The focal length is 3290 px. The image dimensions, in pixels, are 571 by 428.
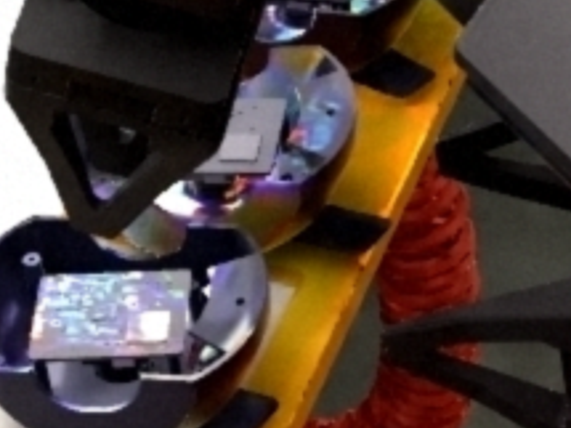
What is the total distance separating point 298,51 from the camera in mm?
1170

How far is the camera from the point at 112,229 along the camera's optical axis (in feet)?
3.414

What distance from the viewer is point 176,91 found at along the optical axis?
951 mm

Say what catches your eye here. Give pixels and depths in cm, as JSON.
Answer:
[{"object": "circuit board", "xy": [110, 336], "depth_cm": 107.6}]

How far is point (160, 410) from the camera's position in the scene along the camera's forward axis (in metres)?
1.057

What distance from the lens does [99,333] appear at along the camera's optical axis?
107.7cm

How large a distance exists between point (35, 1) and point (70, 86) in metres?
0.028

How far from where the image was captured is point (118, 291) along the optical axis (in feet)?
3.583

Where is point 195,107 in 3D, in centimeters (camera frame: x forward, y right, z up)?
(95.2, -2.6, 3.1)

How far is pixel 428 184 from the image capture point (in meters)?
1.509

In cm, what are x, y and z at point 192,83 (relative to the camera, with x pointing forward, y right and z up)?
(95.5, -2.7, 3.8)

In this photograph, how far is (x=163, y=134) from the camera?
98.2cm
